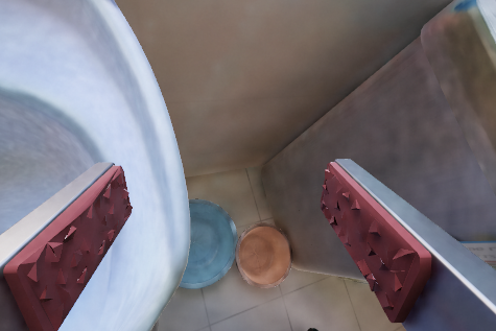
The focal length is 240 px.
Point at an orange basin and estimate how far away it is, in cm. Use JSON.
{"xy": [269, 269], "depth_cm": 97.2}
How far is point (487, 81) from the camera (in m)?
0.329
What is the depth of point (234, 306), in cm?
91.1
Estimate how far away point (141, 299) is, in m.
0.180
